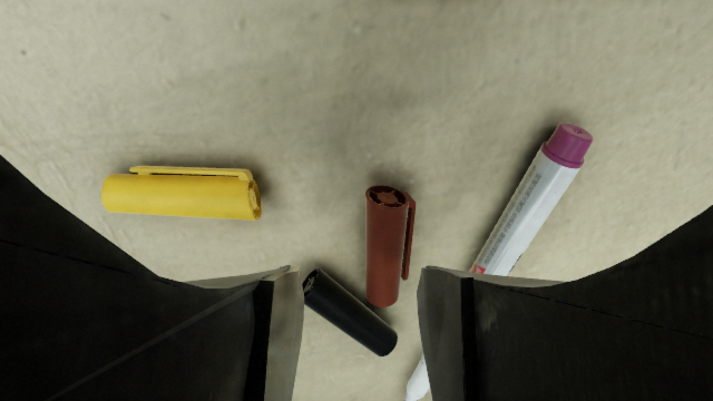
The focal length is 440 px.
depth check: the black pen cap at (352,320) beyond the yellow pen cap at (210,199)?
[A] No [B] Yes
B
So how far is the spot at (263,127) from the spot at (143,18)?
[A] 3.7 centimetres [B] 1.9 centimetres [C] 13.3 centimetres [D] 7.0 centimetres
A
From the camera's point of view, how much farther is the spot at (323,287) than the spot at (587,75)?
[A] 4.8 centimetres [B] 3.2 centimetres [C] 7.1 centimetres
B
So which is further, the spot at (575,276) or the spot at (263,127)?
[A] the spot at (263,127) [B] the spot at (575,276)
B
